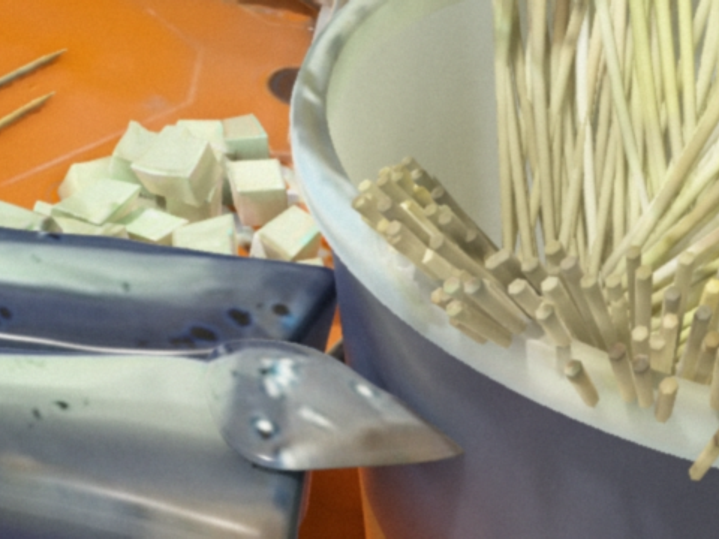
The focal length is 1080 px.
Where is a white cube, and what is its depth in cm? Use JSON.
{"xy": [256, 199], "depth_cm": 48.4}
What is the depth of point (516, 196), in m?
0.337
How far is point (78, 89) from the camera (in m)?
0.552
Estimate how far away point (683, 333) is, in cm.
32.9
